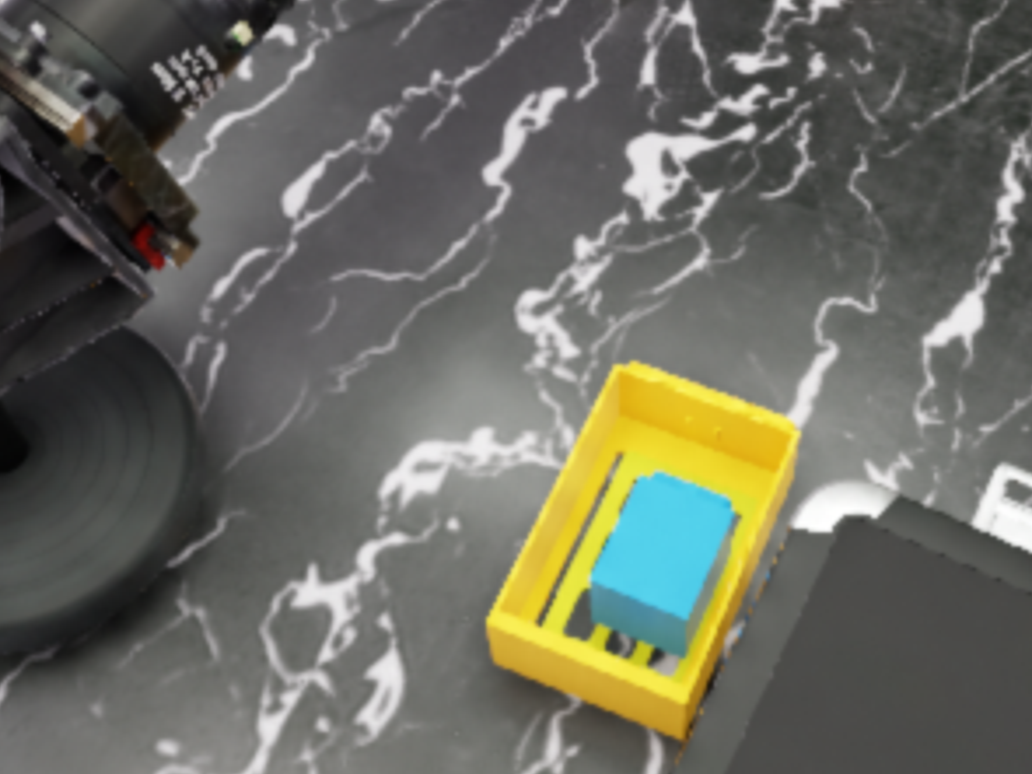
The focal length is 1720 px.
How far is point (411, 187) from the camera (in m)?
0.635
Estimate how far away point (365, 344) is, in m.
0.596
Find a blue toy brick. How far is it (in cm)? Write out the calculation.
Location: (662, 513)
Edge pixels: (629, 636), (695, 485)
Apparent span = √((695 - 629)² + (636 - 485)²) = 165 px
Actual span ≈ 5.1 cm
Distance from the camera = focal length × actual span / apparent span = 1720 × 5.1 / 165 = 53.2 cm
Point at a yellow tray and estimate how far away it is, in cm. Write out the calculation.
Location: (739, 464)
Edge pixels: (578, 696), (706, 389)
Apparent span = √((706 - 578)² + (696 - 389)²) = 333 px
Actual span ≈ 10.3 cm
Distance from the camera = focal length × actual span / apparent span = 1720 × 10.3 / 333 = 53.2 cm
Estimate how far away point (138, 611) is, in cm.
54.0
